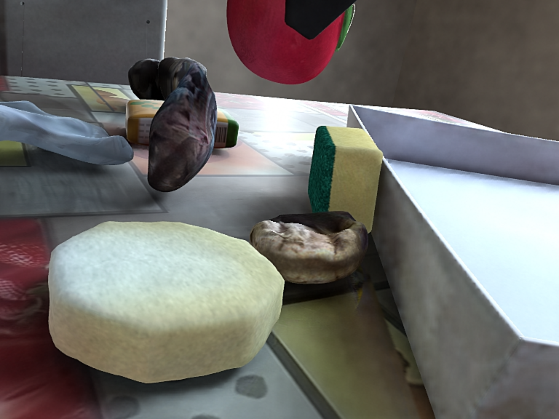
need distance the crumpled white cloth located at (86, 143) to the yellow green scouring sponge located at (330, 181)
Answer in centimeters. 13.2 cm
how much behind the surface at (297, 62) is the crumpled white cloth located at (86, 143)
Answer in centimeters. 4.9 cm
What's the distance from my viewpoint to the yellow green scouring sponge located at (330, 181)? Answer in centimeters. 23.2 cm
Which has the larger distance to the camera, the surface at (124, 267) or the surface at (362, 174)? the surface at (362, 174)
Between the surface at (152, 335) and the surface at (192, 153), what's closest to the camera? the surface at (152, 335)
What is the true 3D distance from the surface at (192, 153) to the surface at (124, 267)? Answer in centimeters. 9.4 cm
